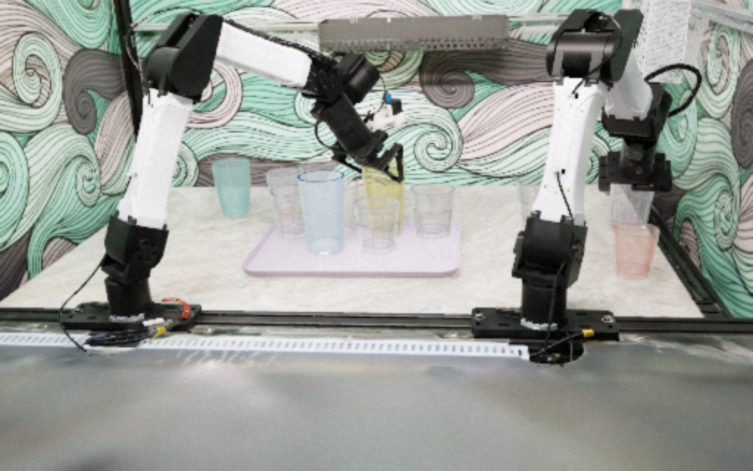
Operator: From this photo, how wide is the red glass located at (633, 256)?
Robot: I'd say 0.2 feet.
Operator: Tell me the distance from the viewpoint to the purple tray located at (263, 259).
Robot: 4.5 feet, roughly.
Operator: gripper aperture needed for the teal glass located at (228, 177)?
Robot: Around 0.2 feet across.
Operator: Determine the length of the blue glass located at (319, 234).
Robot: 0.5 feet.
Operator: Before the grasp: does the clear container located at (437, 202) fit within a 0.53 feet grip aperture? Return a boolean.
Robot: true
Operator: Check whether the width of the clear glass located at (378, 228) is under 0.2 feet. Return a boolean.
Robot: false
